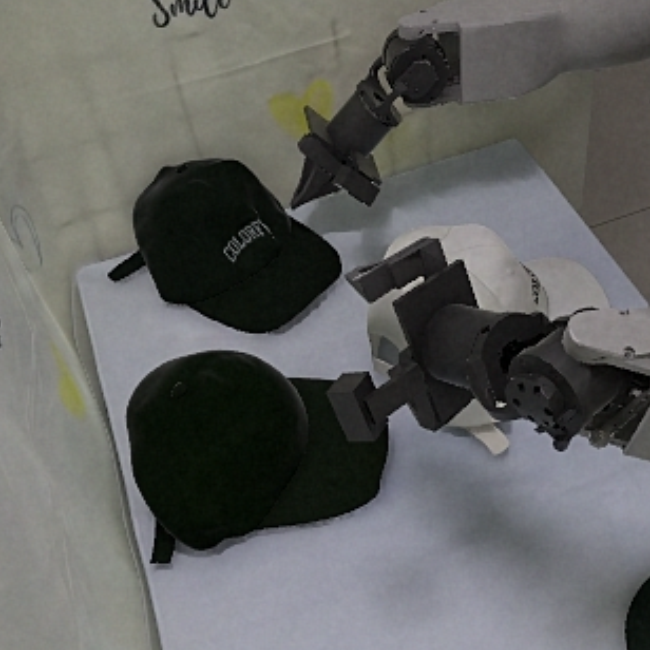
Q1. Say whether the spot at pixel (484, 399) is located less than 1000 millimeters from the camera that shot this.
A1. yes

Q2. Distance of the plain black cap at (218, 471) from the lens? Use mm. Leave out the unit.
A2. 777

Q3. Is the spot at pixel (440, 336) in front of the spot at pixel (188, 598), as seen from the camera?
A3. yes

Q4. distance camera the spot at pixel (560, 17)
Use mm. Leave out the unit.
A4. 960

